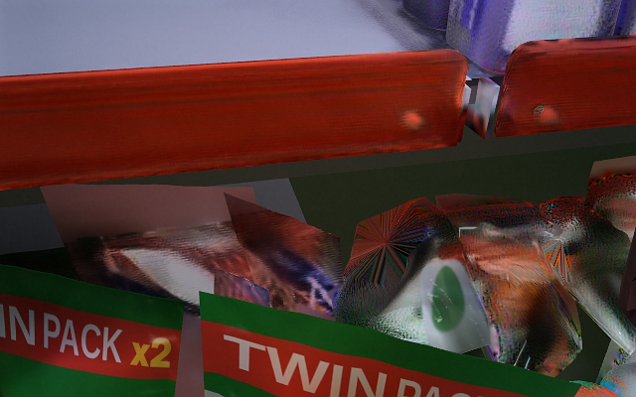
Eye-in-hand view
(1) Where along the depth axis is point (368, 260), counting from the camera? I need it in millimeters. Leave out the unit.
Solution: 479
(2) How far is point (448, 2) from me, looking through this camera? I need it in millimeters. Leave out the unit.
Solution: 387
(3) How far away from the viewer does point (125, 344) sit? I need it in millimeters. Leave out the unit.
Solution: 369
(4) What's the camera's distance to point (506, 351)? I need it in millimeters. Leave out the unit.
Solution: 489
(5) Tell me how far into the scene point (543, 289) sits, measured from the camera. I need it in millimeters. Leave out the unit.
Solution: 470
